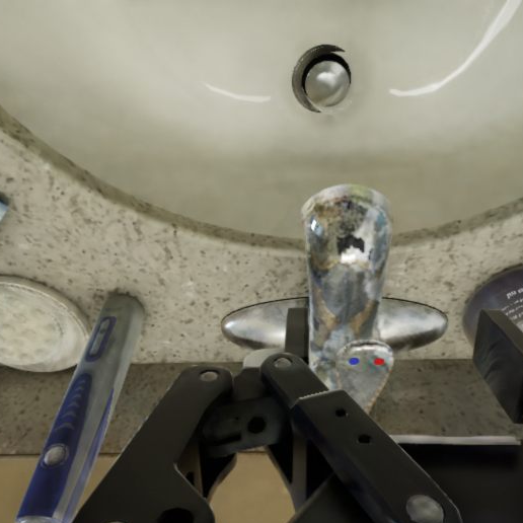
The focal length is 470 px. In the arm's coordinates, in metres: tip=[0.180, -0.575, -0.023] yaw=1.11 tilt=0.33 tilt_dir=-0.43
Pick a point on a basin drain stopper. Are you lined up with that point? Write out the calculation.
Basin drain stopper: pixel (321, 90)
Going straight down, the gripper lands at: (372, 247)
Offset right in the picture ~ -0.015 m
Offset up in the picture ~ -0.001 m
Picture right, in the arm's axes = (cos(yaw), sin(yaw)) = (cos(1.11), sin(1.11)) = (0.445, 0.896)
Picture up, in the arm's axes = (-sin(yaw), cos(yaw)) = (-0.896, 0.445)
Move = offset right * picture right + offset up * picture up = -0.015 * (0.445, 0.896) + (-0.001) * (-0.896, 0.445) = (-0.006, -0.014) m
New position = tip + move = (0.180, -0.575) + (-0.006, -0.014) = (0.174, -0.589) m
Distance to move = sqrt((-0.006)**2 + (-0.014)**2) = 0.015 m
Lined up (within 0.02 m)? 0.015 < 0.02, so yes
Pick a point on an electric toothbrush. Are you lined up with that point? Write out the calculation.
Electric toothbrush: pixel (122, 329)
Going straight down, the gripper lands at: (372, 247)
Offset right in the picture ~ -0.147 m
Offset up in the picture ~ -0.094 m
Picture right, in the arm's axes = (cos(yaw), sin(yaw)) = (cos(1.11), sin(1.11)) = (0.445, 0.896)
Picture up, in the arm's axes = (-sin(yaw), cos(yaw)) = (-0.896, 0.445)
Move = offset right * picture right + offset up * picture up = -0.147 * (0.445, 0.896) + (-0.094) * (-0.896, 0.445) = (0.019, -0.174) m
New position = tip + move = (0.180, -0.575) + (0.019, -0.174) = (0.199, -0.749) m
Distance to move = sqrt(0.019**2 + (-0.174)**2) = 0.175 m
Lined up (within 0.02 m)? 0.175 >= 0.02, so no
